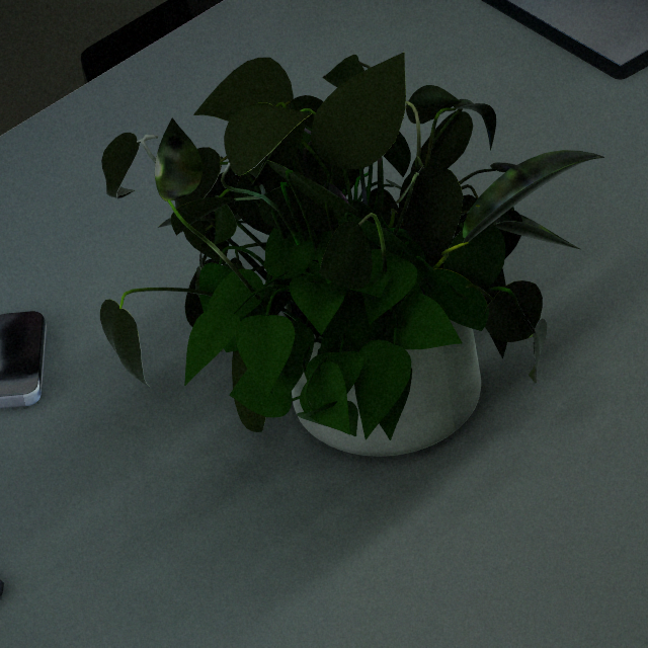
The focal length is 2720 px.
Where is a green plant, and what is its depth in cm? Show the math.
Location: (330, 256)
Edges: (106, 185), (541, 295)
Size in pixels = sqrt((541 - 106)^2 + (295 - 185)^2) = 449 px
Actual size ≈ 39.3 cm
Depth = focal length * actual size / size in pixels = 2720 * 39.3 / 449 = 238.1 cm
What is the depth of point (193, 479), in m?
2.447
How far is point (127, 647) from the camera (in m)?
2.294
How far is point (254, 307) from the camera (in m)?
2.319
